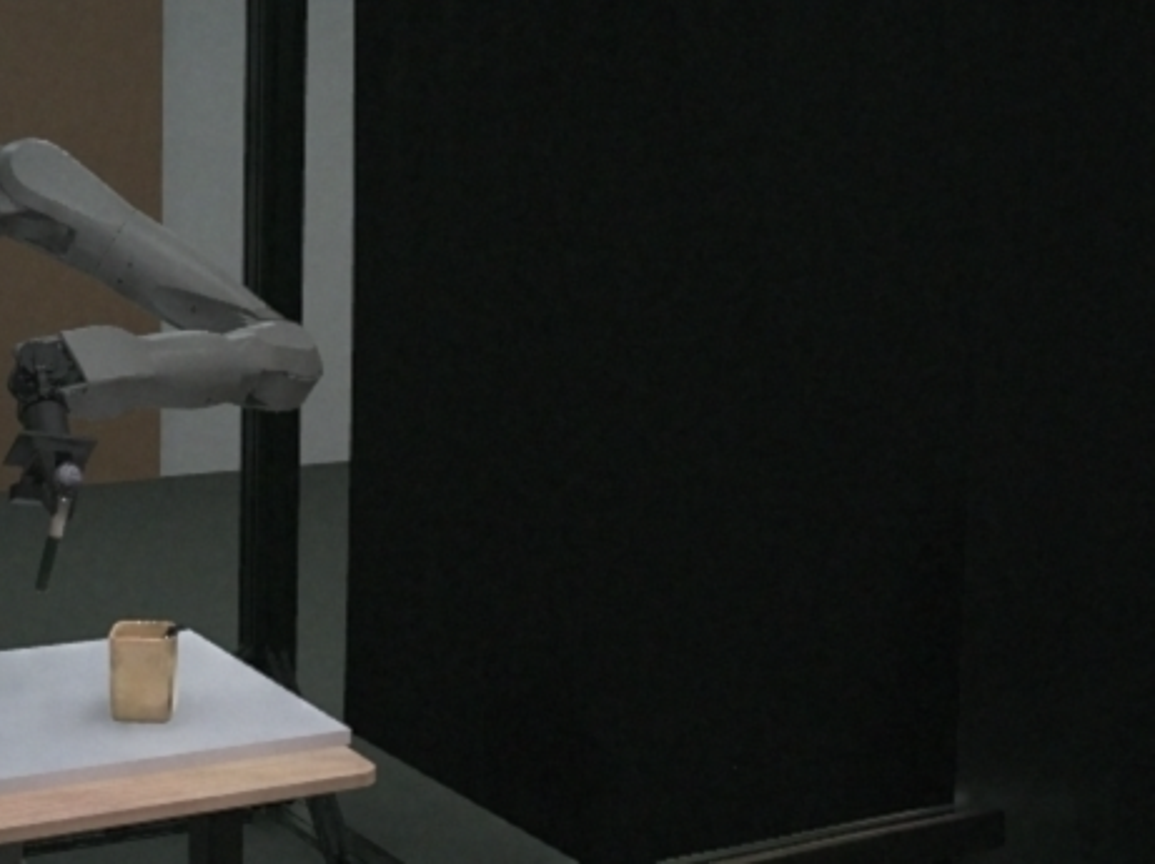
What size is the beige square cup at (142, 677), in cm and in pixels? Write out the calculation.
Physical size ≈ 13.2 cm
Edges: (142, 621), (142, 723)
Size in the image = 723 - 621 = 102 px
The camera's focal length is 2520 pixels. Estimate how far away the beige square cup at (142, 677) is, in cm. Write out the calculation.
Distance from the camera = focal length · physical size / size in the image = 2520 · 13.2 / 102 = 326.1 cm
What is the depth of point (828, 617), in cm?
380.6
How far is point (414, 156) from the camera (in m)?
4.84
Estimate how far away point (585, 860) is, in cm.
450.9
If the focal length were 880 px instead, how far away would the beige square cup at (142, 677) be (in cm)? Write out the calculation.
Distance from the camera = focal length · physical size / size in the image = 880 · 13.2 / 102 = 113.9 cm
